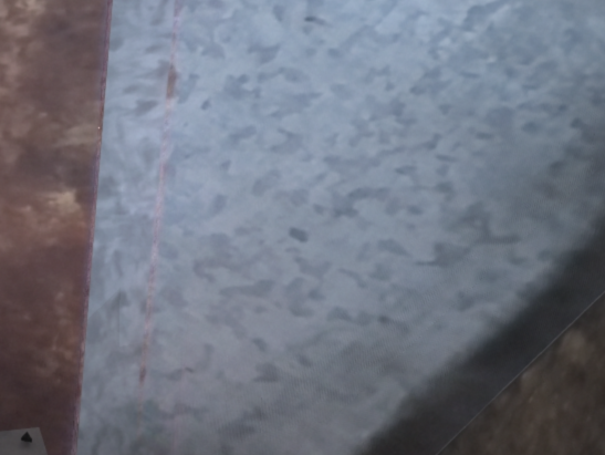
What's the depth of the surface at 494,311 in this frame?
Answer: 217 cm
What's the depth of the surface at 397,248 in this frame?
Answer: 213 cm
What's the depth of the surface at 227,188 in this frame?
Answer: 207 cm
